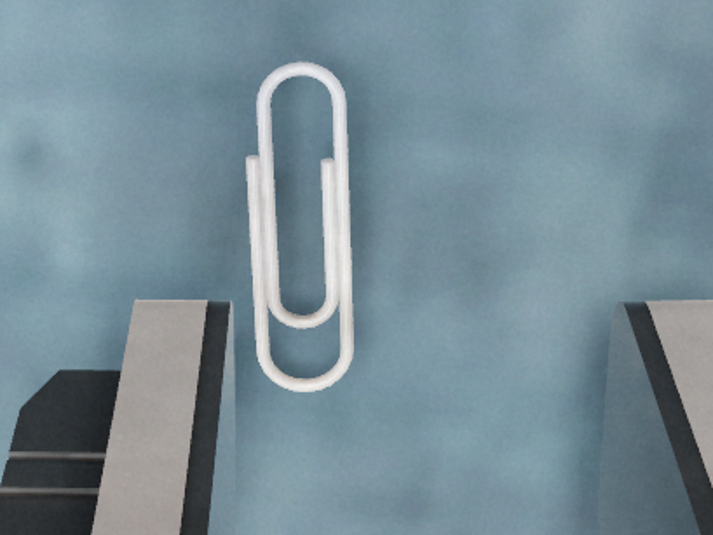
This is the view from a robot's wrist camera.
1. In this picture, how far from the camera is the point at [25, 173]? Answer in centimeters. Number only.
15.9
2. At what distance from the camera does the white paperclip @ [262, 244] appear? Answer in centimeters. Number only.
16.1
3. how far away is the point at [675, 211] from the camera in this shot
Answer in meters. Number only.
0.162
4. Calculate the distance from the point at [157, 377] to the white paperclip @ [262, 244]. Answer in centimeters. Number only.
2.7
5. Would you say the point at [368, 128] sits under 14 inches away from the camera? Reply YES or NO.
YES
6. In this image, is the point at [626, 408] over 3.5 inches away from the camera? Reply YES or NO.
YES
